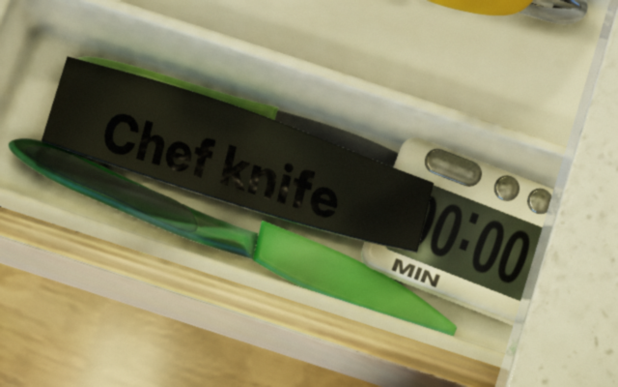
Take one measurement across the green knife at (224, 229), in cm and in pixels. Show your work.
Real size ≈ 21.1 cm
Edge pixels: (10, 140), (455, 325)
Size in pixels = √((455 - 10)² + (325 - 140)²) = 482 px
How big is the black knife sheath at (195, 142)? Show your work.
Real size ≈ 17.2 cm
Edge pixels: (55, 97), (425, 217)
Size in pixels = √((425 - 55)² + (217 - 97)²) = 389 px
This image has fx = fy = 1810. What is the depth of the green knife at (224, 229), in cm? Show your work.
Distance = focal length · real size / size in pixels = 1810 · 21.1 / 482 = 79.2 cm
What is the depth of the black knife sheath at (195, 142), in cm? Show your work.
Distance = focal length · real size / size in pixels = 1810 · 17.2 / 389 = 80.0 cm
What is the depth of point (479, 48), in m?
0.818
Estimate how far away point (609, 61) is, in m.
0.658
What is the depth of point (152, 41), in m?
0.790
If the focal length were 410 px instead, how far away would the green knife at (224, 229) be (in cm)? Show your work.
Distance = focal length · real size / size in pixels = 410 · 21.1 / 482 = 17.9 cm
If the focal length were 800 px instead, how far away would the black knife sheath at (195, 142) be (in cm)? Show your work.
Distance = focal length · real size / size in pixels = 800 · 17.2 / 389 = 35.4 cm
